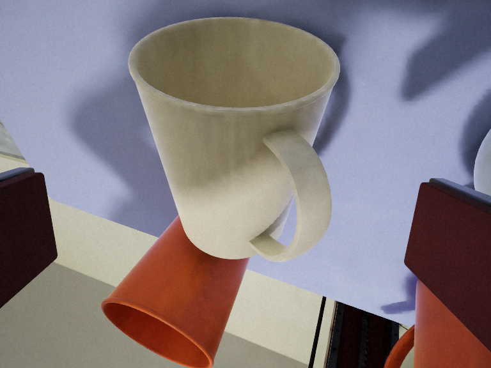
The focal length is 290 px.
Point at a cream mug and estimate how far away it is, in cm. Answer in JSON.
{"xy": [211, 122], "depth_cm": 9.3}
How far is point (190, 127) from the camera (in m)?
0.097
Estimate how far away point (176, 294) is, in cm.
17.2
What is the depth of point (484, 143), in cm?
12.3
